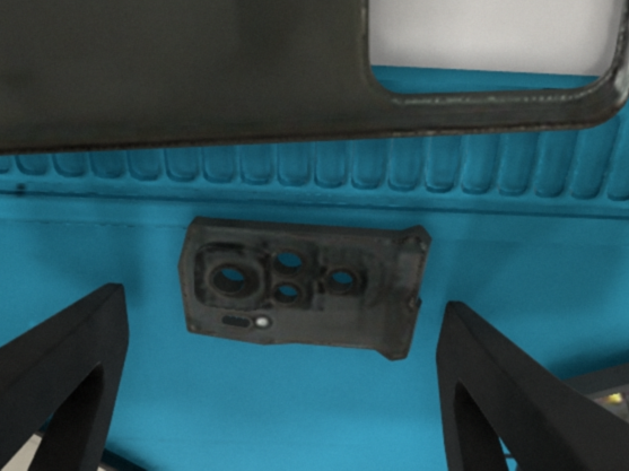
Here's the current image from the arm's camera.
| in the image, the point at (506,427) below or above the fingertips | Below. |
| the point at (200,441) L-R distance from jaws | Left: 0.02 m. |
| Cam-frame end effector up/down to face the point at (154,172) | Up. |
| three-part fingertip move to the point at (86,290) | Left: 0.04 m, up: 0.00 m and forward: 0.01 m. |
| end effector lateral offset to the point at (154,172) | Left: 0.02 m. |
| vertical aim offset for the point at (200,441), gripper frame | Down: 0.04 m. |
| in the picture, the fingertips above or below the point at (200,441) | Above. |
